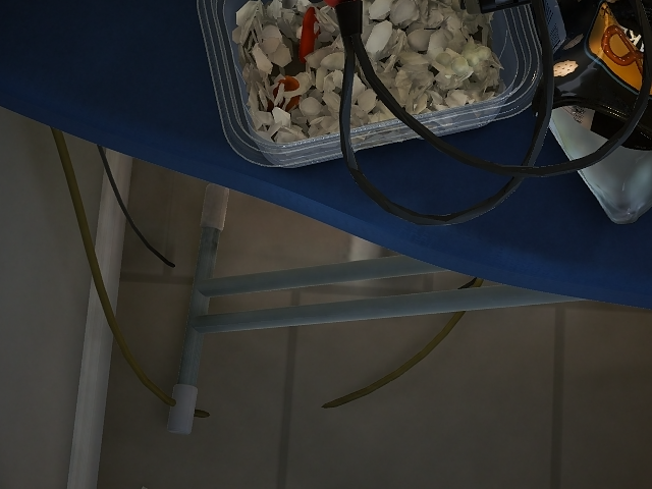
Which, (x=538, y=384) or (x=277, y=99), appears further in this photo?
(x=538, y=384)

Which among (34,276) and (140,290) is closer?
(34,276)

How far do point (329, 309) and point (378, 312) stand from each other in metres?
0.07

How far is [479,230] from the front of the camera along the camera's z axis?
0.95m

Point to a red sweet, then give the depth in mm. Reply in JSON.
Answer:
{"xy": [309, 34], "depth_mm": 956}

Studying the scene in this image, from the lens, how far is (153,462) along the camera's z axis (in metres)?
1.84

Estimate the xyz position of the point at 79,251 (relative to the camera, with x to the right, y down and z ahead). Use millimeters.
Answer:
(-269, 7, 1754)

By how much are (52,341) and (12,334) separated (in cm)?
15.8

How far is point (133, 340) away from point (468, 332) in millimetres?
393

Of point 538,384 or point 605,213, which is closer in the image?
point 605,213

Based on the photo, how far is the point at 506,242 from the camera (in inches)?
37.33

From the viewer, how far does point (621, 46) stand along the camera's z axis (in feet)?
2.93

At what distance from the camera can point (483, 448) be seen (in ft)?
6.00

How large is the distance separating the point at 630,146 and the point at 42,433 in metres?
0.85

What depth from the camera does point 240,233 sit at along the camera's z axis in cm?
191.9

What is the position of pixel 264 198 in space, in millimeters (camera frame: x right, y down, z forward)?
(-39, -29, 1002)

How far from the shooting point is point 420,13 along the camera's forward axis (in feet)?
3.14

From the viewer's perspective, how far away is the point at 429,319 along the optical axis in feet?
6.16
